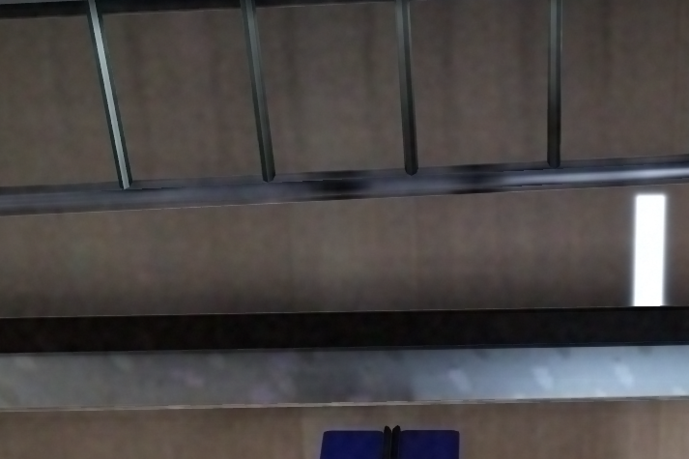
**Question:** lateral offset of the spot at pixel <505, 328> from the end effector's fingertips.
**Answer:** Right by 0.02m

**Question:** Forward gap along the gripper's pointing direction between gripper tips and the spot at pixel <505, 328>?
**Answer:** ~0.03m

**Question:** Identify whether the spot at pixel <523, 379> is left or right of the gripper in the image.
**Answer:** Right

